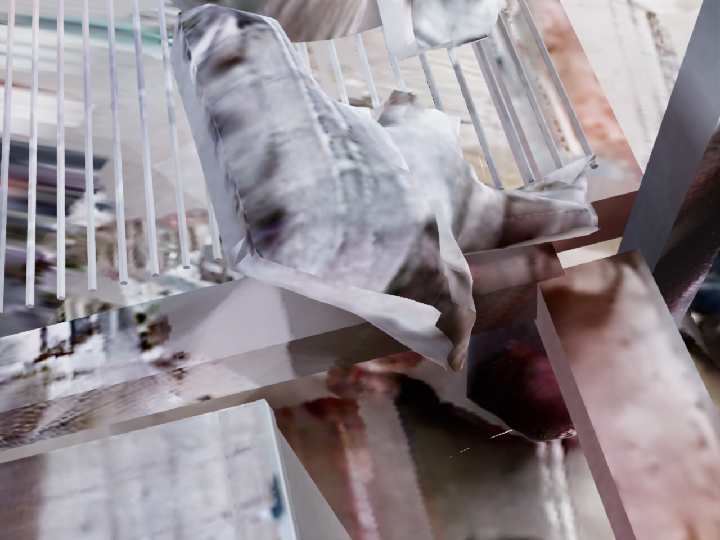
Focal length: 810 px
From the lens, point column 389, row 97 is about 33.9 centimeters away.
The depth of point column 499, row 218 is 31.8 centimeters.
The camera sees point column 260, row 143 at a depth of 26.1 centimeters.
The additional distance from the camera to point column 581, row 204, beyond point column 283, row 286, is 5.7 centimeters.
From the camera's viewpoint, the farther of point column 227, row 206 and point column 392, row 128 is point column 392, row 128.
Measured point to point, point column 581, row 204 and point column 260, row 143 are 14.4 centimeters apart.
